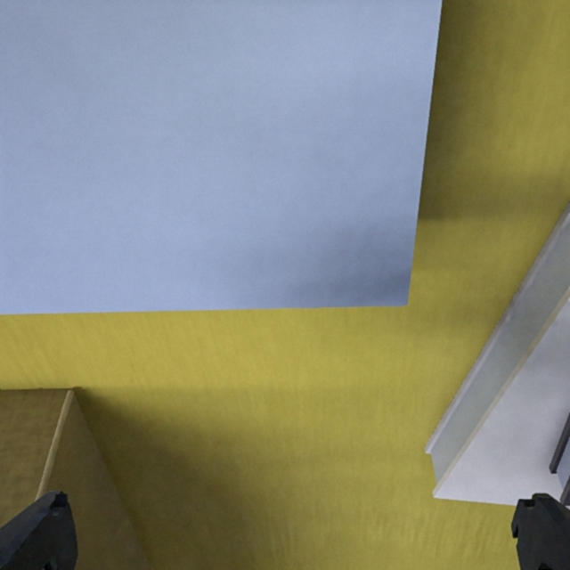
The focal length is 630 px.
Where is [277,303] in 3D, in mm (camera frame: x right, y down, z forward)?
(-2, 5, 182)

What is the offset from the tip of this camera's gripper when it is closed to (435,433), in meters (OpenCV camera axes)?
(0.068, 0.023, 0.167)

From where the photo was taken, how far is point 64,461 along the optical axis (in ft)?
0.863

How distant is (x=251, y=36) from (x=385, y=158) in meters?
0.042

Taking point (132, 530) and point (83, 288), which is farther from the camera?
point (132, 530)

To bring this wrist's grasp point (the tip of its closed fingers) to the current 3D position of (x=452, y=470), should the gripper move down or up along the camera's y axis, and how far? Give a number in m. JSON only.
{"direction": "down", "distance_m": 0.033}

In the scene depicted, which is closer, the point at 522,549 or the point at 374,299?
the point at 522,549

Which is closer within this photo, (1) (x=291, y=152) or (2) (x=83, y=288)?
(1) (x=291, y=152)

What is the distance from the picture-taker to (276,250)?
0.168 m

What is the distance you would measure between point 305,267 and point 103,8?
0.264 feet

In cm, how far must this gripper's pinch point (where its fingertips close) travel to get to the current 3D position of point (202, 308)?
7.2

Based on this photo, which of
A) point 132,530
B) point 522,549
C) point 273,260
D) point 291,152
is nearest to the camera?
point 522,549

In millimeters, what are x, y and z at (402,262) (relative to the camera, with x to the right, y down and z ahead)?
(32, -6, 171)

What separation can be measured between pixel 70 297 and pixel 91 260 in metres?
0.016

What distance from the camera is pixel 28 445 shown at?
0.831ft

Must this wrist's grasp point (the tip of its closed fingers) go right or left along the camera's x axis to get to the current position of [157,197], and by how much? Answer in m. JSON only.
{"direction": "left", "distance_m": 0.034}

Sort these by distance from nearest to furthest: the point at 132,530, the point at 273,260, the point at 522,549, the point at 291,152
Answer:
the point at 522,549
the point at 291,152
the point at 273,260
the point at 132,530

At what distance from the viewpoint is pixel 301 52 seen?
5.13 inches

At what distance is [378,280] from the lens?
175 millimetres

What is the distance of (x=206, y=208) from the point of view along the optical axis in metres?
0.158

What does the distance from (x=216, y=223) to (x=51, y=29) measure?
5.8 centimetres

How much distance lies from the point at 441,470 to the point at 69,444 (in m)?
0.165

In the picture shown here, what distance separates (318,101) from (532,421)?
169 mm

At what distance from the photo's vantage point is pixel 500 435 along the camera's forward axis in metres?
0.253

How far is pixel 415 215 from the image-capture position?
0.160 meters

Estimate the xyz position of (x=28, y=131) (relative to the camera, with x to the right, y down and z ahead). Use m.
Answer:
(-0.058, -0.035, 0.143)

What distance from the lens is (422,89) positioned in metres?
0.136
